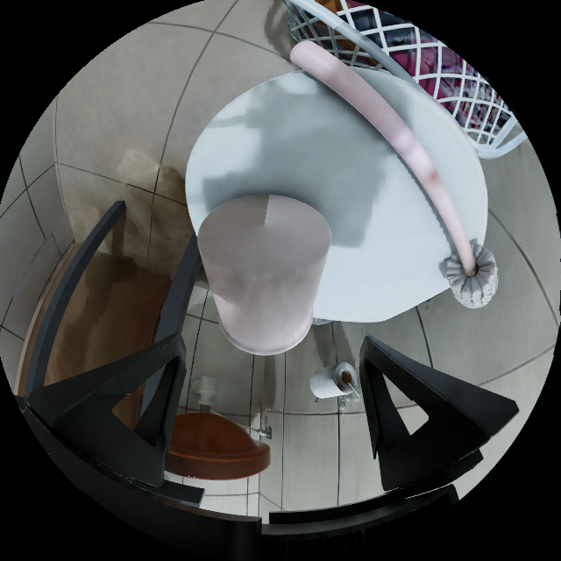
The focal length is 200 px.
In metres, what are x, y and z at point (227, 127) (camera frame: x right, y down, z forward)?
(-0.040, -0.117, 0.118)

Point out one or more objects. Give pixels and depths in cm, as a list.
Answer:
- white toilet paper roll (333,379): 46.0 cm
- pink handled brush (472,266): 15.7 cm
- pink brush holder (245,253): 11.3 cm

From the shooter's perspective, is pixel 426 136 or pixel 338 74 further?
pixel 426 136

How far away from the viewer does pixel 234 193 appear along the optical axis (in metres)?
0.16

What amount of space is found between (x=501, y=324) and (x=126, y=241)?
52.43 inches

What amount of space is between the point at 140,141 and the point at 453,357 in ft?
3.31

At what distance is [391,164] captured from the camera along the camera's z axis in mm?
126

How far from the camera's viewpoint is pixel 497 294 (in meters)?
0.24

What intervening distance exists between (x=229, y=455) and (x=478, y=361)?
64.6cm

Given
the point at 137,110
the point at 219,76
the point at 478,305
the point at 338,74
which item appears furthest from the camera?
the point at 137,110

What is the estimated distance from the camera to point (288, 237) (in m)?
0.12

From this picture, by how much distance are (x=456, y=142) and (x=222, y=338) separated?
108.1 cm

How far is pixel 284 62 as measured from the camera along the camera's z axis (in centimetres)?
26.8

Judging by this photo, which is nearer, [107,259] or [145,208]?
[145,208]

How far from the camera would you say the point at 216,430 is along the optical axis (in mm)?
463

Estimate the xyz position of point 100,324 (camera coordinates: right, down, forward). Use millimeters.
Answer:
(-856, 210, 662)

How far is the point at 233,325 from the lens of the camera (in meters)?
0.16

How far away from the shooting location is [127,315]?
2.521 feet
